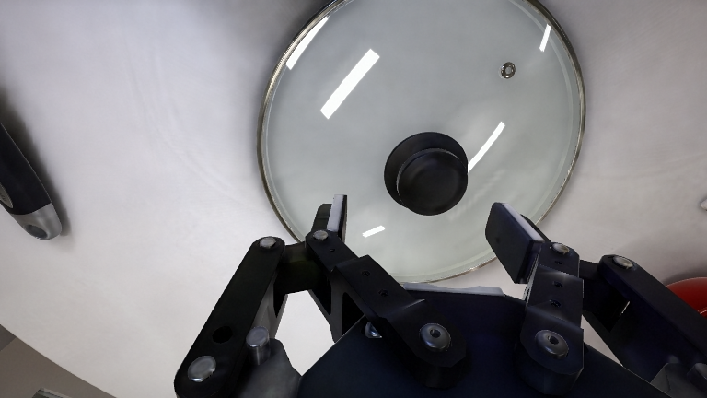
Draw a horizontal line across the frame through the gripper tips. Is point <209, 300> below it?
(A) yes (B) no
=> (A) yes
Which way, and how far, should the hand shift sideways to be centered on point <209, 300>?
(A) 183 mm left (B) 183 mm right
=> (A) 183 mm left
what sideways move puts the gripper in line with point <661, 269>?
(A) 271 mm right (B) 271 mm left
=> (A) 271 mm right
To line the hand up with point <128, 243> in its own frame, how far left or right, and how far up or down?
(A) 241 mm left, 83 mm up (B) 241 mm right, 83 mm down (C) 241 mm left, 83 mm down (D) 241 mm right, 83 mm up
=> (C) 241 mm left, 83 mm down
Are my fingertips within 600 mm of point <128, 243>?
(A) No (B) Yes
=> (B) Yes
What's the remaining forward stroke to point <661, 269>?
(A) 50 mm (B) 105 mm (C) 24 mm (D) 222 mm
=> (B) 105 mm
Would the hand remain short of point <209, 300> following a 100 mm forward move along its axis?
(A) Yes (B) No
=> (B) No
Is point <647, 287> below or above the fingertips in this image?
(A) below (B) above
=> (A) below
